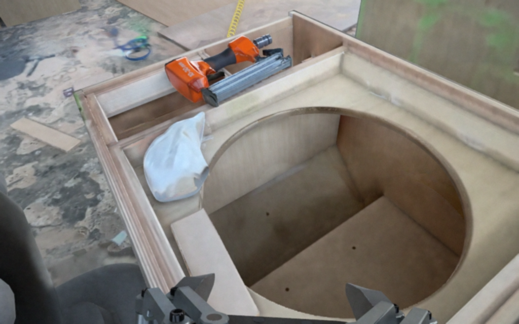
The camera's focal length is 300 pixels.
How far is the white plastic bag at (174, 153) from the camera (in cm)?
53.2
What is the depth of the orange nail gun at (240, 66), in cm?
63.7
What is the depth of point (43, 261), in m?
0.509
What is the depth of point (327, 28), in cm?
73.3
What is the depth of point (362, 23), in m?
1.244
